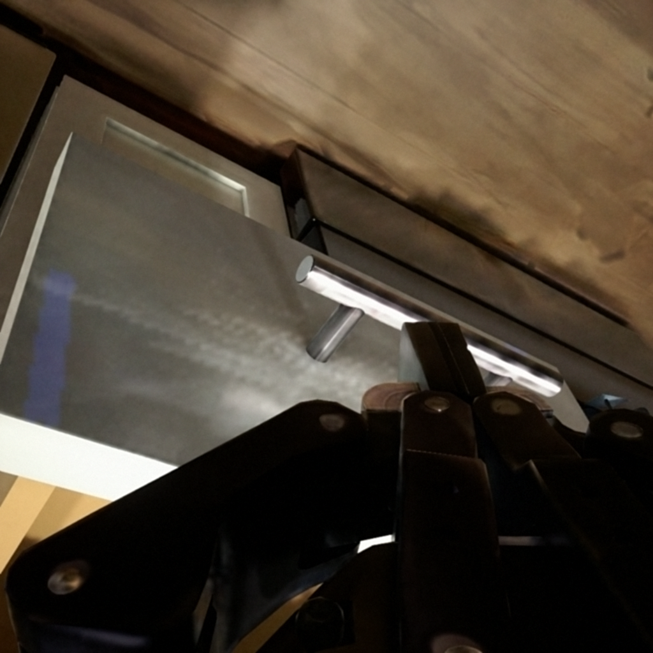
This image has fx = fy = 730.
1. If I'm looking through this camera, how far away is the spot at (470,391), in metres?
about 0.136 metres
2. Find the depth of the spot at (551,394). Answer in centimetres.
about 30.9 centimetres
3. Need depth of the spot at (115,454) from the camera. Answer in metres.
about 0.189 metres
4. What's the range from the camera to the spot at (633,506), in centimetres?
about 9.5 centimetres
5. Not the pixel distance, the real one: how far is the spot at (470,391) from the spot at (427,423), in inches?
about 0.8 inches
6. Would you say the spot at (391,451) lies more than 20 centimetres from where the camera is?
no
